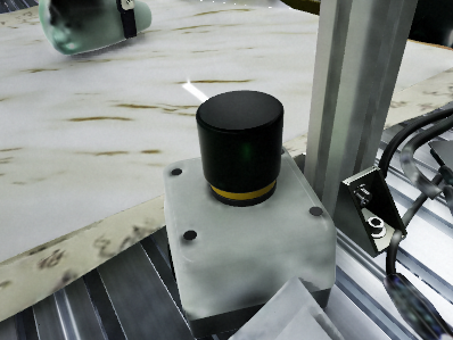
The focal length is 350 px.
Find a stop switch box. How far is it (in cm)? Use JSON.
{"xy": [238, 231], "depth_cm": 14.7}
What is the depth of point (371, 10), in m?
0.141
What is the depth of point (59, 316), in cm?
19.4
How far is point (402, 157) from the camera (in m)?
0.243
